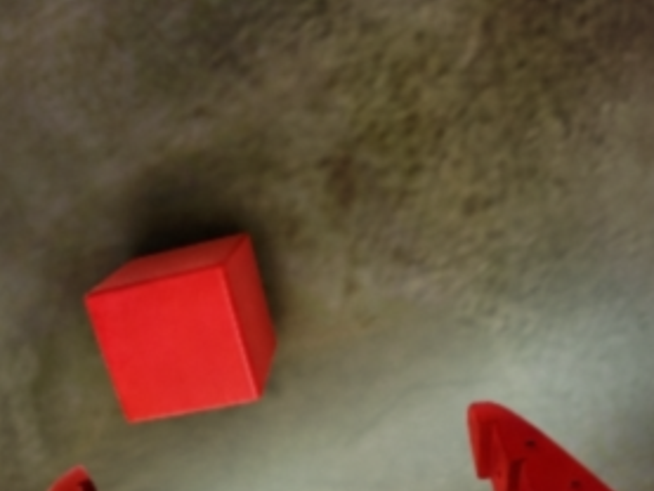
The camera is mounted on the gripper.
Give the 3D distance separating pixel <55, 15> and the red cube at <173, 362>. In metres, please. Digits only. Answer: 0.109
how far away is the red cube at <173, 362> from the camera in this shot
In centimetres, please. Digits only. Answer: 15.4
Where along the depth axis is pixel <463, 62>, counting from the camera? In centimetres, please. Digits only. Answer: 17.3
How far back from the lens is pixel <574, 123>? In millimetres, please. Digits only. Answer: 175
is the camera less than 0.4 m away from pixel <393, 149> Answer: Yes.
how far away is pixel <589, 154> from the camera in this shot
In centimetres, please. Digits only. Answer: 17.7
